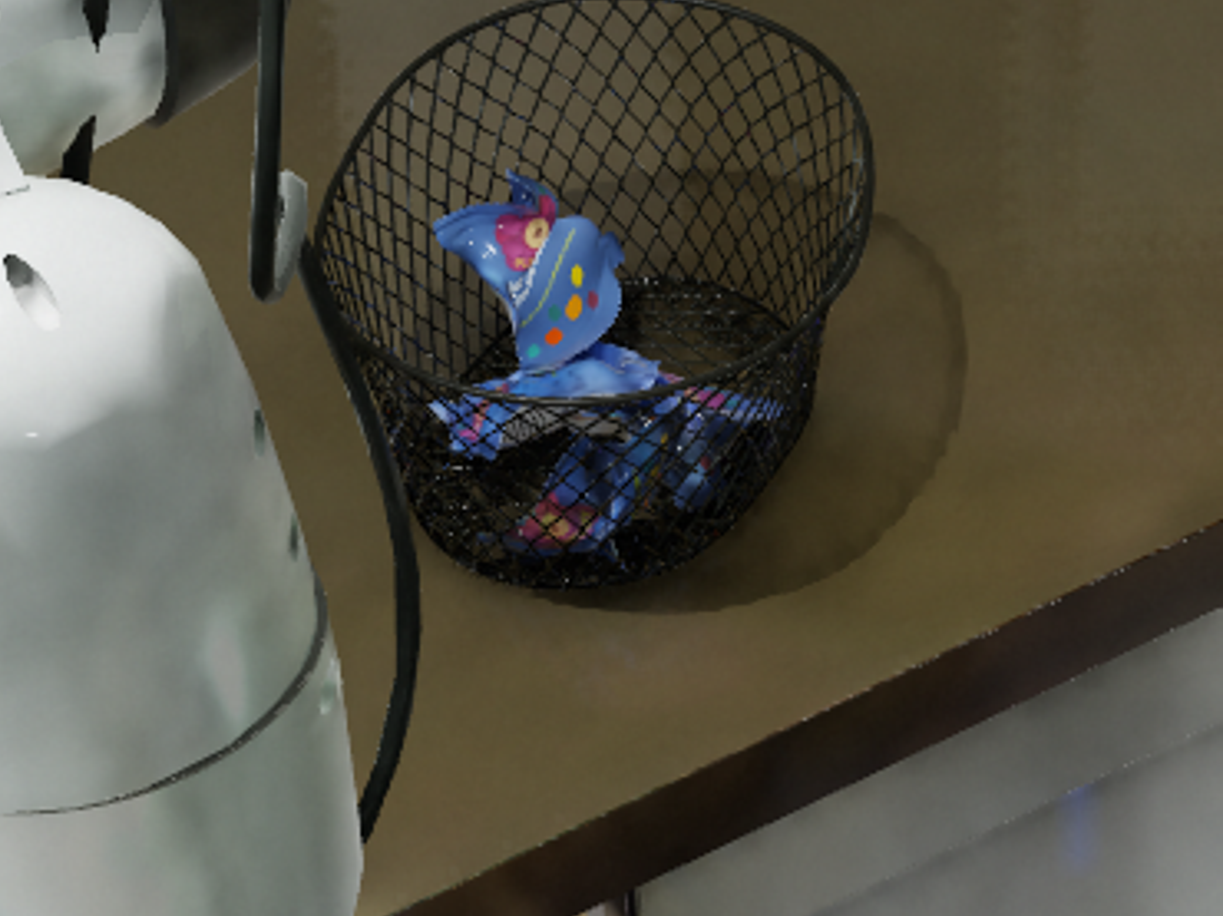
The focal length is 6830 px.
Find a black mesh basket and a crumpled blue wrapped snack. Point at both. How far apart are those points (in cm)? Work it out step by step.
Black mesh basket: pixel (801, 388), depth ≈ 218.5 cm
Crumpled blue wrapped snack: pixel (573, 312), depth ≈ 223.8 cm
Gap across the image ≈ 7.6 cm
Depth gap = 223.8 - 218.5 = 5.3 cm
Straight-line distance = sqrt(gap across the image^2 + depth gap^2) = sqrt(7.6^2 + 5.3^2) = 9.3 cm
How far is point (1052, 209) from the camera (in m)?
2.296
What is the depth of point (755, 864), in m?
2.181
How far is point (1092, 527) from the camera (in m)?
2.185
